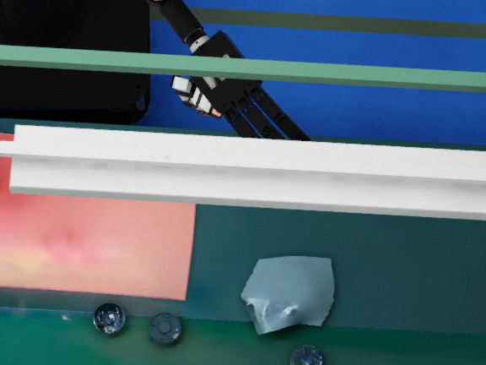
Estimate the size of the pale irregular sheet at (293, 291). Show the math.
Actual size ≈ 20.2 cm
Edges: (243, 299), (333, 286)
Apparent size = √((333 - 243)² + (299 - 286)²) = 91 px
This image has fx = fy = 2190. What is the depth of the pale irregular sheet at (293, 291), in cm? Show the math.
Depth = focal length · actual size / apparent size = 2190 · 20.2 / 91 = 486.1 cm
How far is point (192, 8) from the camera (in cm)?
589.7
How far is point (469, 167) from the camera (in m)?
3.83
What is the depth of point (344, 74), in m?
3.89
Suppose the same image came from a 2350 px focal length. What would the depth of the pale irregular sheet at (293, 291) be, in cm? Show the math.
Depth = focal length · actual size / apparent size = 2350 · 20.2 / 91 = 521.6 cm
